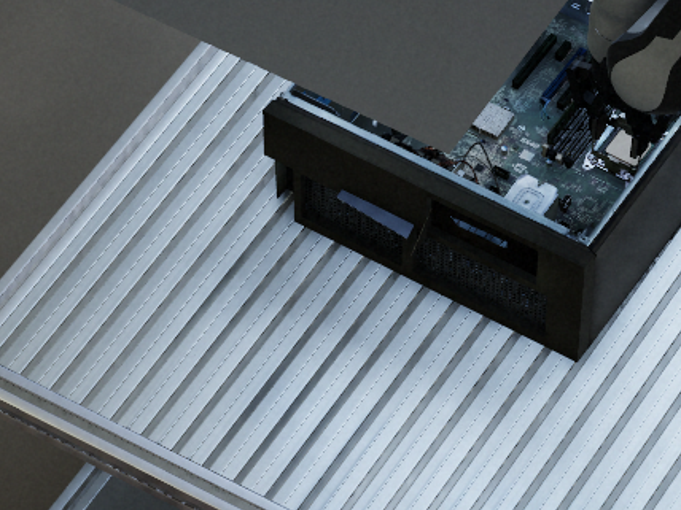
Q: Estimate the camera's range to the spot at 113,331. Answer in meters.
A: 4.28 meters
Q: Estimate the camera's range to the spot at 10,7. Answer in meters.
A: 5.48 meters
Q: Estimate the camera's range to the spot at 355,345. Answer in meters.
A: 4.27 meters
Q: Estimate the camera's range to the spot at 400,304. Answer in meters.
A: 4.30 meters
Q: Estimate the camera's range to the spot at 70,420. Answer in meters.
A: 4.21 meters
